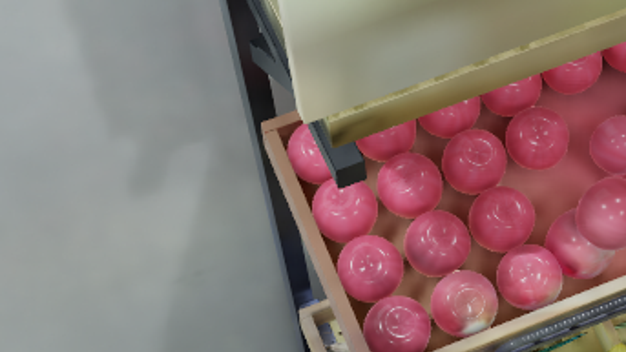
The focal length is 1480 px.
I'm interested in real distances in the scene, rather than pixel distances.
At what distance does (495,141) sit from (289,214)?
0.369 metres

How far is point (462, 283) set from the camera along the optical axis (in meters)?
1.639

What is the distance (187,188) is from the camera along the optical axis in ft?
6.455

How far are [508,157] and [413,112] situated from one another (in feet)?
1.288

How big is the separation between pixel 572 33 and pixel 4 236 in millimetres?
836

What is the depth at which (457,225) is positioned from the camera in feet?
5.502

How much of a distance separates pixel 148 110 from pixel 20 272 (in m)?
0.321

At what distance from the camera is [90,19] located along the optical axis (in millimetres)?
1663

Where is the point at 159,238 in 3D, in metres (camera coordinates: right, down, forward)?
(-0.207, 0.084, 2.032)

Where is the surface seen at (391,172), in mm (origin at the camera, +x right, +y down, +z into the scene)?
(91, -4, 1708)

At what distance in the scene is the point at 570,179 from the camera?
176.7 centimetres

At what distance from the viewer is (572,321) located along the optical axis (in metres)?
1.636

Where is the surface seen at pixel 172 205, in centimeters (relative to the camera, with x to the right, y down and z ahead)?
(-18.5, 3.9, 198.4)

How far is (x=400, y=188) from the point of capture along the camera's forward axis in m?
1.697

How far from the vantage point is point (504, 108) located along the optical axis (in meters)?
1.759

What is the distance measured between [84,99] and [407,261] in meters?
0.423

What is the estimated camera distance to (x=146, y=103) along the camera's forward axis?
5.926 ft
